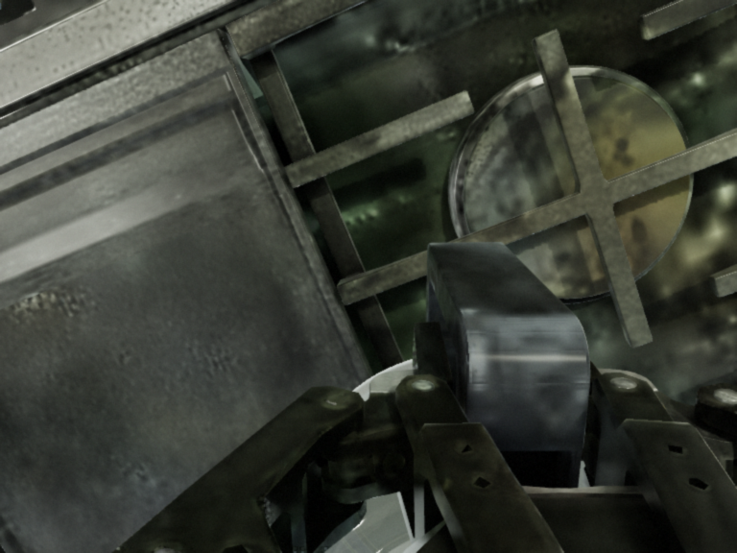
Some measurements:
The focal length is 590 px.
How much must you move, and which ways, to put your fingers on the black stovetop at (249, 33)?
84 millimetres to the left, 97 millimetres up and 112 millimetres forward to get there.
